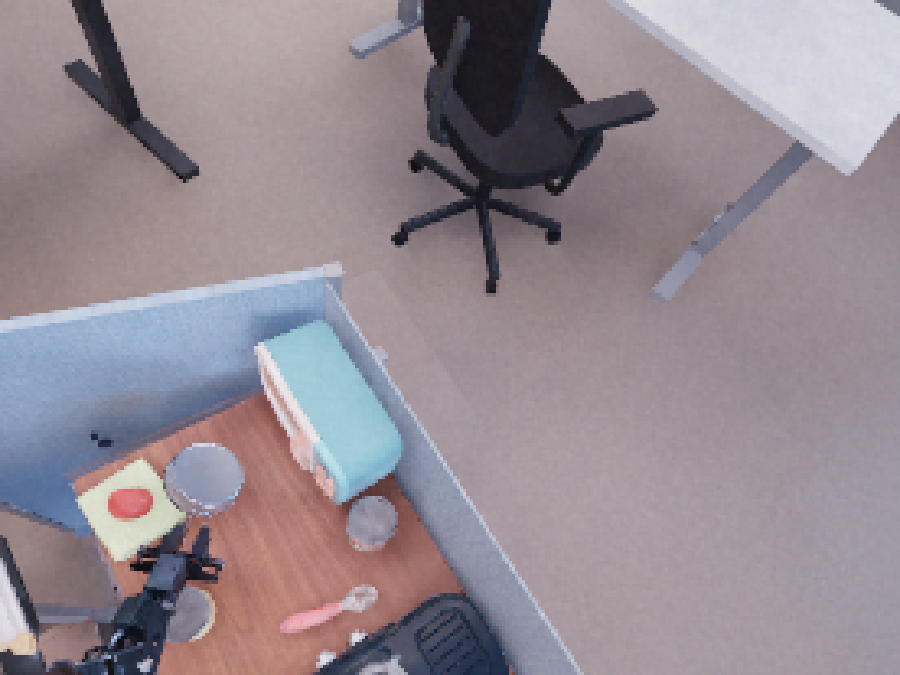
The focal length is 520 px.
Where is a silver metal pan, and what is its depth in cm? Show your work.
Position in the image: (207, 494)
Opposite edges: (176, 508), (231, 453)
Size in the image = sqrt((231 - 176)**2 + (508 - 453)**2) = 78 px
Real size ~ 9.5 cm
Distance = focal length * real size / size in the image = 520 * 9.5 / 78 = 63.3 cm
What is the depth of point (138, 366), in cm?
74.1
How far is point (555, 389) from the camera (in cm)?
174.3
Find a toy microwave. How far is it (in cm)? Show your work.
Position in the image: (317, 366)
Opposite edges: (276, 335), (371, 482)
Size in the image = sqrt((371 - 276)**2 + (482 - 335)**2) = 175 px
Real size ~ 23.2 cm
Distance = focal length * real size / size in the image = 520 * 23.2 / 175 = 68.9 cm
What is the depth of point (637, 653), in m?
1.47
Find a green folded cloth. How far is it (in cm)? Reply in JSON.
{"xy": [154, 523], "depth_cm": 71.5}
